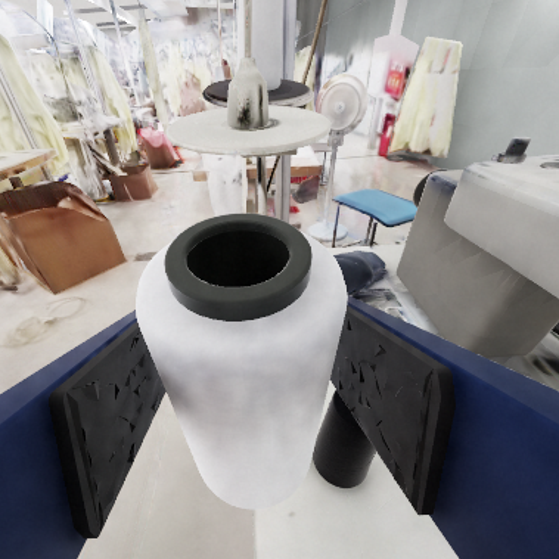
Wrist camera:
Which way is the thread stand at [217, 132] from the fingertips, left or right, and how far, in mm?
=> left by 16 mm
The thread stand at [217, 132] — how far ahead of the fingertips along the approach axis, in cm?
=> approx. 14.6 cm
